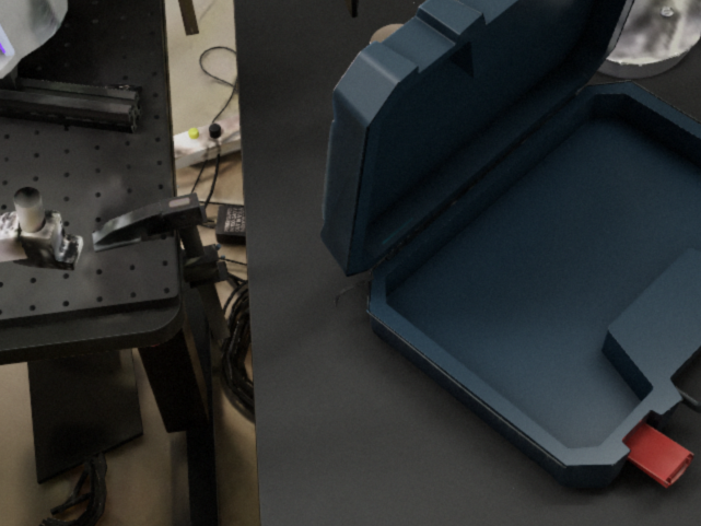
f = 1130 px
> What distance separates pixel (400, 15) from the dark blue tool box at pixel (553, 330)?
Going straight from pixel (400, 15) to the dark blue tool box at pixel (553, 330) covers 450 millimetres.
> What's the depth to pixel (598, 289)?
The z-distance from the camera to pixel (598, 289) is 1075 millimetres.
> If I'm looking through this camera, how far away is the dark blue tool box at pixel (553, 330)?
Along the camera's viewing axis, the dark blue tool box at pixel (553, 330) is 1050 millimetres out.
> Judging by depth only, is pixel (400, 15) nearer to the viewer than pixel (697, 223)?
No
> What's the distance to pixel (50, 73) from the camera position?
Pixel (50, 73) has a depth from the camera of 1153 millimetres.
